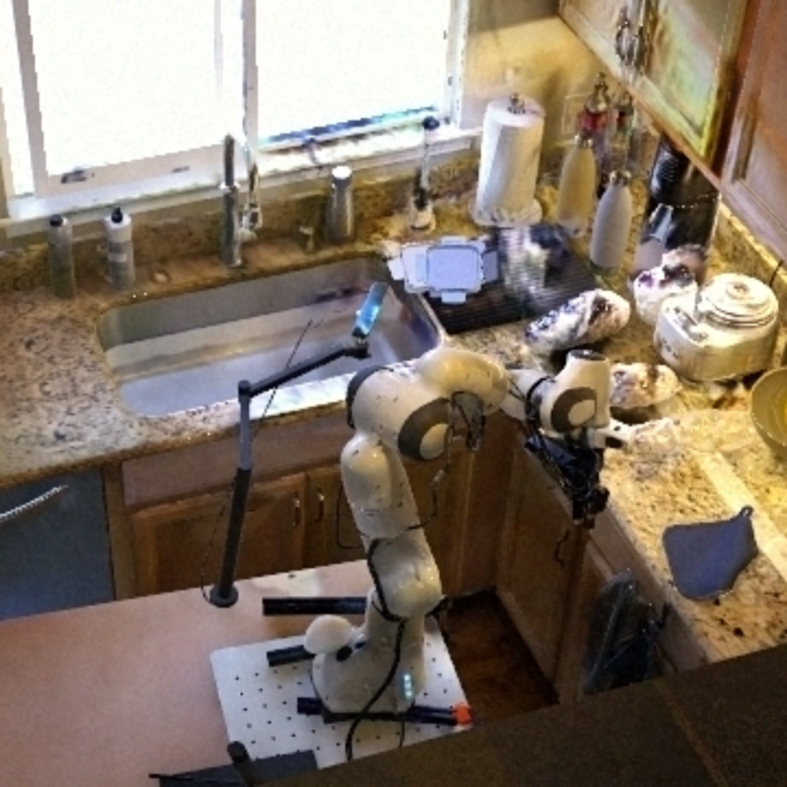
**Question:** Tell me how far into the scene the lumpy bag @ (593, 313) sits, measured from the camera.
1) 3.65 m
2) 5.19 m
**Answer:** 1) 3.65 m

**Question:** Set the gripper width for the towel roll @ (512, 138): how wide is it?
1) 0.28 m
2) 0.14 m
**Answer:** 2) 0.14 m

